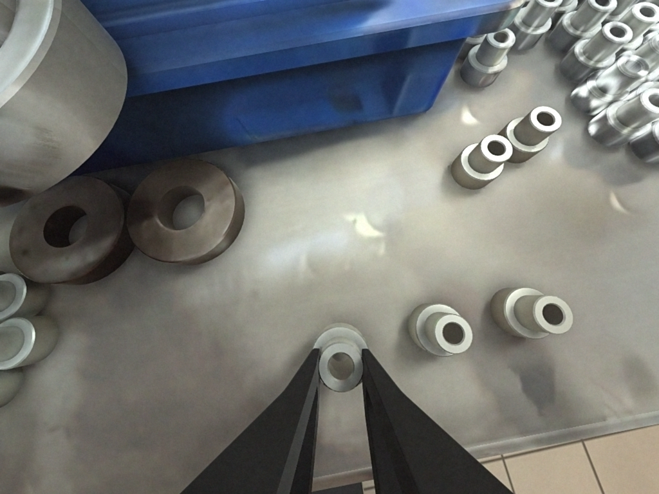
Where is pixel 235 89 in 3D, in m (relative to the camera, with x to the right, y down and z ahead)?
(-0.055, -0.092, 0.126)

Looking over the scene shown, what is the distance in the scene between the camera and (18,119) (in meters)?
0.06

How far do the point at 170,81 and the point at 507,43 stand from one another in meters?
0.22

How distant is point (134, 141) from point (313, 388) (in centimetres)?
19.0

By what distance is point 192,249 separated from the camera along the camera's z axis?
0.14m

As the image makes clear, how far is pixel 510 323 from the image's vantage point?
12.4cm

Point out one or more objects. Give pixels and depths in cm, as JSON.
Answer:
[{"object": "brown steel ring", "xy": [157, 214], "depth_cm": 14.3}, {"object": "steel bush", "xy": [629, 116], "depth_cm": 14.6}]

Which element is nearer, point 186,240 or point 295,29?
point 295,29

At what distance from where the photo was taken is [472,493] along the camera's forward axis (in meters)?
0.04

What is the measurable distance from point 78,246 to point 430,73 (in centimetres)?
25.3

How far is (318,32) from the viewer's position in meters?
0.10

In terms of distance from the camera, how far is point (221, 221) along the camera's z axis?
141 millimetres

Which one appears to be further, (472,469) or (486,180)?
(486,180)

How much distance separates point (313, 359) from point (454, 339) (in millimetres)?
80

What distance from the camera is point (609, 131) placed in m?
0.15

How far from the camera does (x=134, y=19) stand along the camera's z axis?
0.10 m

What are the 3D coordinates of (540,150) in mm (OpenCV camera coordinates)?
(144, -66, 148)

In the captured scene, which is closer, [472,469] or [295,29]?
[472,469]
